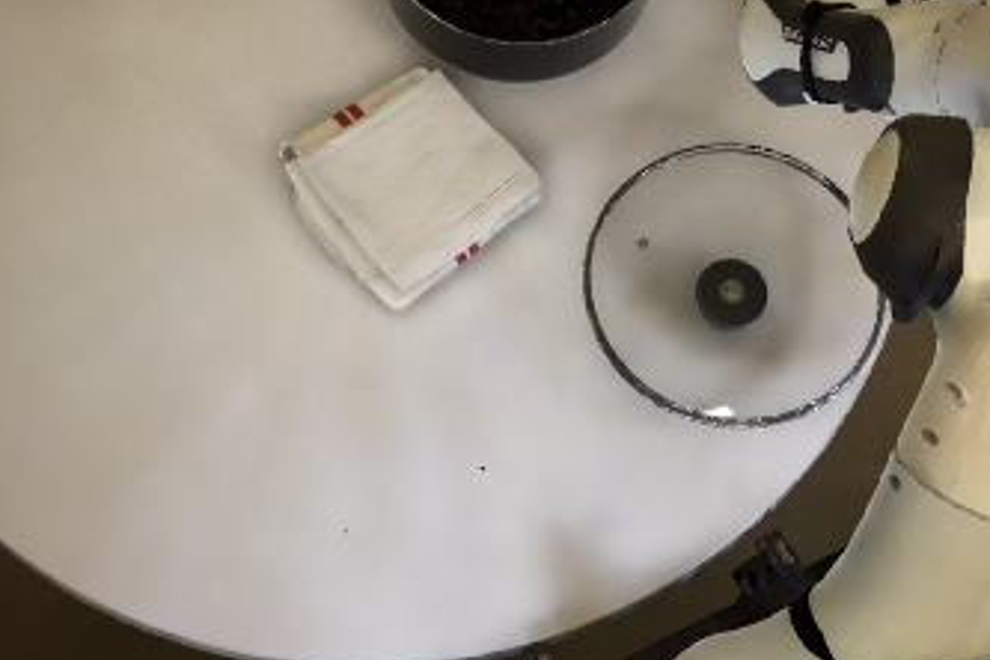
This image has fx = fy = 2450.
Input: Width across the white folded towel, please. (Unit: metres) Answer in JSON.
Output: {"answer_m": 0.17}
